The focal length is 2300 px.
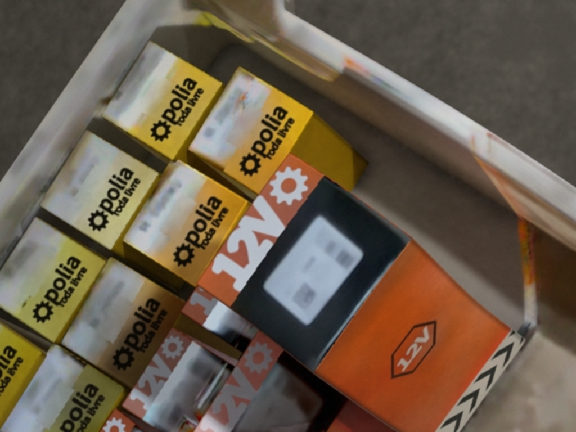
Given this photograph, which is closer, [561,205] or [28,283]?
[561,205]

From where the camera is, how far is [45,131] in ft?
4.120

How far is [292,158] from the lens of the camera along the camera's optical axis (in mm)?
1077

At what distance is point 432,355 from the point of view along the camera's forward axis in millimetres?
1117

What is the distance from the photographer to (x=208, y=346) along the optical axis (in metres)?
1.222

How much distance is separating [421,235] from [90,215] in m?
0.179

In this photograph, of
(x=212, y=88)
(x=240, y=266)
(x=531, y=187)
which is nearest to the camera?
(x=240, y=266)

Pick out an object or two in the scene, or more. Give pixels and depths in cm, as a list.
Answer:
- yellow box (103, 207): 122.0 cm

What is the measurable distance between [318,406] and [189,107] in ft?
0.636

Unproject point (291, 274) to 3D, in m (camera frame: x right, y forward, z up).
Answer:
(0.002, 1.058, -0.027)

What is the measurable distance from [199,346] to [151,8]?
199 millimetres

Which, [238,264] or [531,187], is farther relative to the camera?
[531,187]

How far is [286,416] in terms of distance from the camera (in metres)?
1.120

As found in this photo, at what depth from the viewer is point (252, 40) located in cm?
127.1

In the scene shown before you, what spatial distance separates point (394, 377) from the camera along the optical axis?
3.612ft

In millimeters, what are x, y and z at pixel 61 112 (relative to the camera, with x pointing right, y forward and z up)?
(-124, 1255, 57)

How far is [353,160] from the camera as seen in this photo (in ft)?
4.099

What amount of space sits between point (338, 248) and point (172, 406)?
166 mm
